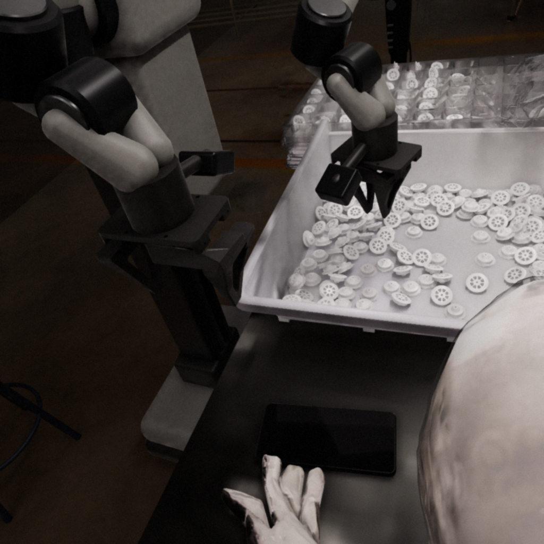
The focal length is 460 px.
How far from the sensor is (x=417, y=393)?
552 mm

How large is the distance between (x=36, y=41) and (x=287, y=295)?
45.0 centimetres

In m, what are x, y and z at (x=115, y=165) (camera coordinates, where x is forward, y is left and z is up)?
(0.335, 0.114, 0.078)

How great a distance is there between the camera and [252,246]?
2.010m

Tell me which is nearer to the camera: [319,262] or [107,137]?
[107,137]

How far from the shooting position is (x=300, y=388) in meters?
0.588

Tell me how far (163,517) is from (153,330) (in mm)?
1285

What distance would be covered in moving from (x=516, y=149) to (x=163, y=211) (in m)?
0.661

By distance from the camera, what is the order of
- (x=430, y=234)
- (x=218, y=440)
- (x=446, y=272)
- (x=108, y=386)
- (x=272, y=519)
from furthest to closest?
(x=108, y=386) > (x=430, y=234) > (x=446, y=272) > (x=218, y=440) > (x=272, y=519)

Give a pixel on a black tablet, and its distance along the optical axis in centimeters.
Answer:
(287, 432), 53.5 centimeters

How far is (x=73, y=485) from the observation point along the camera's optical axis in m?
1.333

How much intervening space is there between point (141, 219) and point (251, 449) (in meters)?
0.312

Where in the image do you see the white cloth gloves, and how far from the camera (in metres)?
(296, 528), 0.437 metres

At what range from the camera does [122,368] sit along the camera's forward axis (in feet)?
5.334

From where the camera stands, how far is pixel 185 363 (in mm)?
1216

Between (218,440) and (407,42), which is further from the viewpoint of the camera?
(407,42)

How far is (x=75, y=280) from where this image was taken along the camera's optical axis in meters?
2.064

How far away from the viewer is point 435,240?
0.728 metres

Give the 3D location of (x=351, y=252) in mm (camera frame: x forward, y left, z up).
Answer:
(728, -126, 31)
